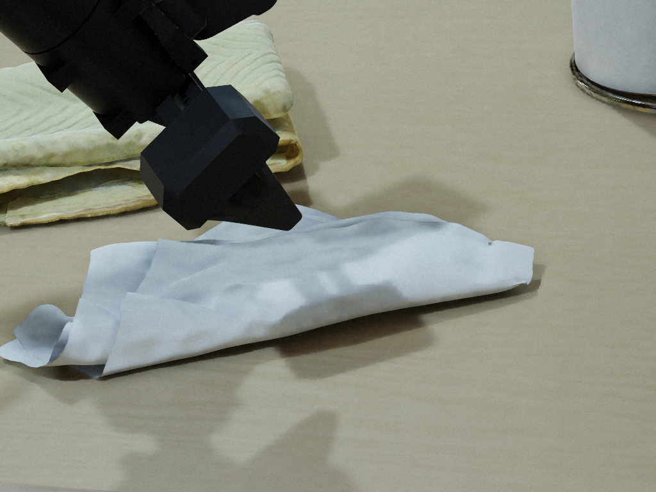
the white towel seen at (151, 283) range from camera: 1.34 metres
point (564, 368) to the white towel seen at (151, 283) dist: 0.23 metres
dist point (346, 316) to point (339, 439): 0.11 metres
